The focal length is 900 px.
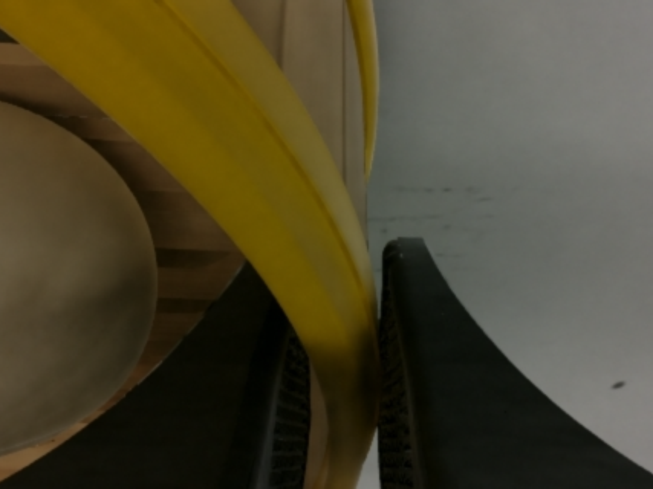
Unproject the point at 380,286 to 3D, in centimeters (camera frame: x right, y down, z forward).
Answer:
(1.3, 1.0, 21.4)

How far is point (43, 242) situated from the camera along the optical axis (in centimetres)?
10.2

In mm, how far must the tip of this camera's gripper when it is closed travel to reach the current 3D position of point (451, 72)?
58

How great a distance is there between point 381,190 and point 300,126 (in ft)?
0.354

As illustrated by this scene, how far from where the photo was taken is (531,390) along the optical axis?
0.080 meters

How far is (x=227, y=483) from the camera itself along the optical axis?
2.56 inches

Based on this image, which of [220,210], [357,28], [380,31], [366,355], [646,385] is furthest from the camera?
[646,385]

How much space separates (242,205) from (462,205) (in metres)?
0.125

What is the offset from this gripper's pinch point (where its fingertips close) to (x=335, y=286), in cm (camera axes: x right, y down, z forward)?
(-0.2, -0.5, -3.8)

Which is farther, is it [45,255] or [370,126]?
[370,126]

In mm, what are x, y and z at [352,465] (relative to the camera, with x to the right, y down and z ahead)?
(3, 27, 108)

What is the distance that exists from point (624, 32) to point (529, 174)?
3.8 cm

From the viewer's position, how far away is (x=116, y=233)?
0.363 feet

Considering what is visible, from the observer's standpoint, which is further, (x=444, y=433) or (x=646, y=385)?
(x=646, y=385)

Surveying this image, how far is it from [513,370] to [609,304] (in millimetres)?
145

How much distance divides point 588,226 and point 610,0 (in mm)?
61

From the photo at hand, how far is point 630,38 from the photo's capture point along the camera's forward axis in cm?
15.4

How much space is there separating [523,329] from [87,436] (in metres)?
0.170

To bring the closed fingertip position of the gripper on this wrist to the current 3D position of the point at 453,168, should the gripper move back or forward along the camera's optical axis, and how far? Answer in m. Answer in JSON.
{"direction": "forward", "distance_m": 0.057}

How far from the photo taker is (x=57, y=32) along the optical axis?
2.24 inches

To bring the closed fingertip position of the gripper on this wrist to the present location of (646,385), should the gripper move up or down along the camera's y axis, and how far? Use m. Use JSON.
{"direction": "down", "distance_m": 0.031}

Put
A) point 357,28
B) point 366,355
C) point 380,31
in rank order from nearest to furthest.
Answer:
point 366,355
point 357,28
point 380,31

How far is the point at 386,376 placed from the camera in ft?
0.357

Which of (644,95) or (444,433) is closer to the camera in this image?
(444,433)

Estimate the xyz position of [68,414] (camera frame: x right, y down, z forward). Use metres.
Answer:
(-0.033, 0.022, 0.115)

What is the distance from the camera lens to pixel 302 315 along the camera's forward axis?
0.082 metres

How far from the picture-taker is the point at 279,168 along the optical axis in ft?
0.246
